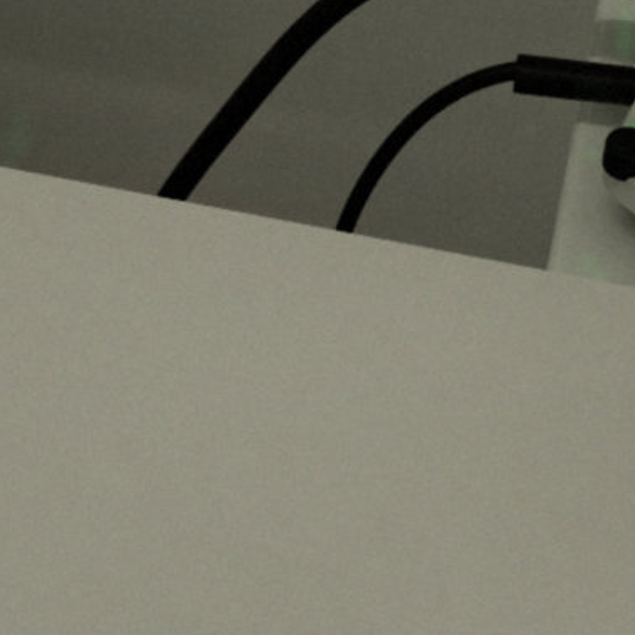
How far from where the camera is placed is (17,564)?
19.64 inches

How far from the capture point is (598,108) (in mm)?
802

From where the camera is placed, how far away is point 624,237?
0.759m

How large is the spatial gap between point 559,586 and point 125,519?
88 millimetres

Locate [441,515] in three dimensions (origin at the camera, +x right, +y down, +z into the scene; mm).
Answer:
(25, 40, 514)

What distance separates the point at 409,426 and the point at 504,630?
5.6cm

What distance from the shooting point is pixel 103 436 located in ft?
1.720

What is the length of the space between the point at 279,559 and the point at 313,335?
0.064 metres

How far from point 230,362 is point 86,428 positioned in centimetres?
3.6

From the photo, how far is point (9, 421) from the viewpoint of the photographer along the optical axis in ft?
1.725

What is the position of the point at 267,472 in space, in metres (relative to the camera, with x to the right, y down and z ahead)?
(-0.010, 0.032, 0.520)

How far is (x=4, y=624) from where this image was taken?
0.488 meters

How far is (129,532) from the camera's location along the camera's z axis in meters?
0.506

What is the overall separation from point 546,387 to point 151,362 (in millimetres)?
85

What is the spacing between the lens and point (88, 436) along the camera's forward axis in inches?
20.63

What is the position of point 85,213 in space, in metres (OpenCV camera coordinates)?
(-0.053, -0.024, 0.572)

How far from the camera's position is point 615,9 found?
0.840 m
